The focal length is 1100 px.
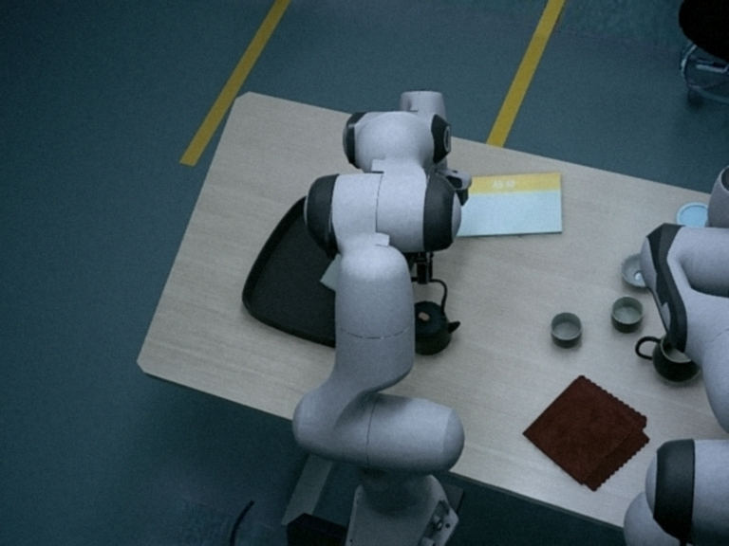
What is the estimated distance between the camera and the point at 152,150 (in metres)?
3.608

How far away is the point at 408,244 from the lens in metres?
1.510

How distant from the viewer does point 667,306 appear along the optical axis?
1343 millimetres

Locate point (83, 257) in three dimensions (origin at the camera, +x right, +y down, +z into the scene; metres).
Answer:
(-0.874, -0.049, 3.424)

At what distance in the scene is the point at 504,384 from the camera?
2013mm

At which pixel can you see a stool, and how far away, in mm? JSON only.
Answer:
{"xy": [700, 18], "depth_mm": 2832}

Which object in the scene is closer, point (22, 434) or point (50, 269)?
point (22, 434)

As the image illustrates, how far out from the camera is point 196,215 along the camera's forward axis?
2.333 metres

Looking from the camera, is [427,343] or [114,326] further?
[114,326]

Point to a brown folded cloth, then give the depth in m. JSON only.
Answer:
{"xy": [635, 441], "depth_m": 1.914}

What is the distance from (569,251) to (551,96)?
1.425 m

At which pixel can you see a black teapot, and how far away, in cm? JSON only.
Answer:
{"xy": [425, 344], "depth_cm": 203.7}

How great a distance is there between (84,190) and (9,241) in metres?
0.285

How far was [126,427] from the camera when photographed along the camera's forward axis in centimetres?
308.6

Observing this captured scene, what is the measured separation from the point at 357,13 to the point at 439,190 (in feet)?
7.913

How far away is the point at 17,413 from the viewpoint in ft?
10.394

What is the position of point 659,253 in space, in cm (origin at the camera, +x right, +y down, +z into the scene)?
(38.2, -2.5, 143.0)

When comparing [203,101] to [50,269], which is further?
[203,101]

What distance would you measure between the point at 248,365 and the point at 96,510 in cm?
108.6

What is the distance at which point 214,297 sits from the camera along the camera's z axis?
7.273ft
